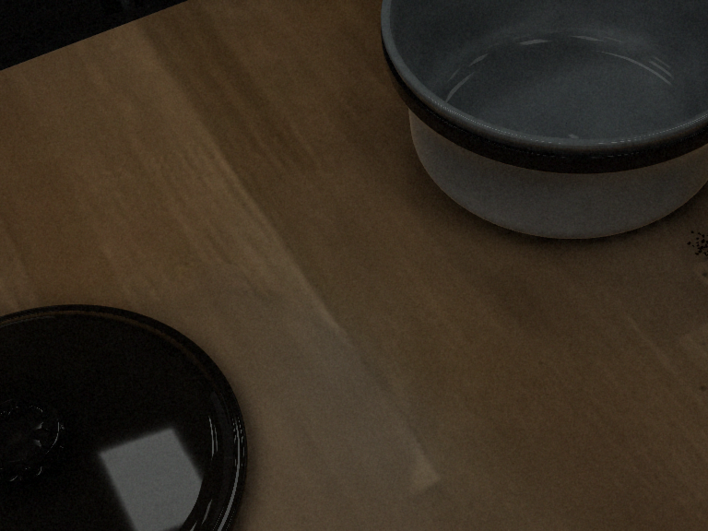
Range to the spot at pixel (252, 404), in centimeters?
Answer:
37.9
The spot at pixel (163, 468) — depth, in centimeters?
Answer:
35.2
What's the depth of the spot at pixel (499, 331) in this frame, in centimeters?
Answer:
39.1
The spot at pixel (510, 112) and the spot at pixel (499, 331): distance, in centimeters?
Answer:
9.7
Who's closer to the camera, the spot at pixel (92, 295) or the spot at pixel (4, 104)?
Answer:
spot at pixel (92, 295)
which is nearer, the spot at pixel (510, 112) or the spot at pixel (292, 407)
Answer:
spot at pixel (292, 407)
How far are the spot at pixel (92, 295) and the spot at pixel (292, 407) from each other, in centimeters?
Answer:
8.2
